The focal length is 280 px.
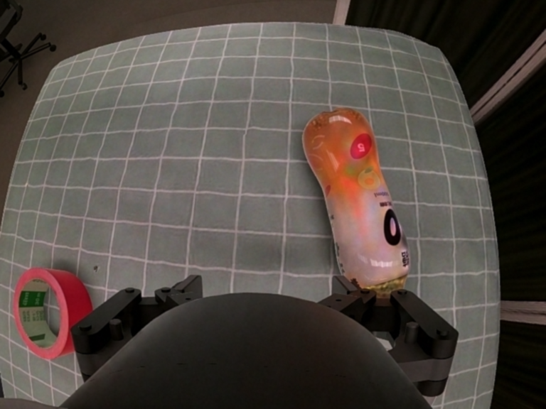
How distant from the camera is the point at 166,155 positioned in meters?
0.296

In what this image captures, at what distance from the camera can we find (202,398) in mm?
21

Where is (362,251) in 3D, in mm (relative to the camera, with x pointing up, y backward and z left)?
(-37, -205, -69)

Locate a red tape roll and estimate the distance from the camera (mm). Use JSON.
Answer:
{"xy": [28, 297], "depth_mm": 225}

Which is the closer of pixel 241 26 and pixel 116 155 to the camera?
pixel 116 155

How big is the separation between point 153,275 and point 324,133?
8.57 inches

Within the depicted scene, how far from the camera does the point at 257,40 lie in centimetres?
34.2

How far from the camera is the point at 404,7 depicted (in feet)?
1.585

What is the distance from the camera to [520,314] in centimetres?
40.7

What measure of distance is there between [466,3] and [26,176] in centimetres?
82.2

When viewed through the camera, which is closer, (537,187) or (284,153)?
(284,153)

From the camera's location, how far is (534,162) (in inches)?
14.80

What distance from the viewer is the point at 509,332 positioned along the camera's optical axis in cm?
44.5

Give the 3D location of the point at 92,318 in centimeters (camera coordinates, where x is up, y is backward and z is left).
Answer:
(-4.4, -8.4, 6.9)

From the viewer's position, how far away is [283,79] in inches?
12.61

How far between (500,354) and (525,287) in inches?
8.61

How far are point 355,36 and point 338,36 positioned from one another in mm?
27

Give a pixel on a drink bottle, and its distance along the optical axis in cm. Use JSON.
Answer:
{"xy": [334, 135], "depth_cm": 22.6}

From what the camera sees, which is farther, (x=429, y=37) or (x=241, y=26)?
(x=429, y=37)
